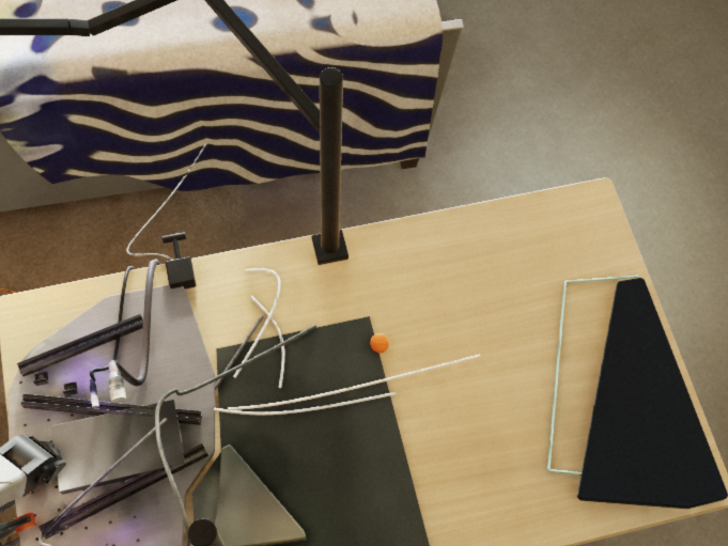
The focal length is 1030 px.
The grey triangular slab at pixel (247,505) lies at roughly 1.7 m from the camera.
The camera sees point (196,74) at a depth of 2.2 m.
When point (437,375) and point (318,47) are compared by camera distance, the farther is point (318,47).
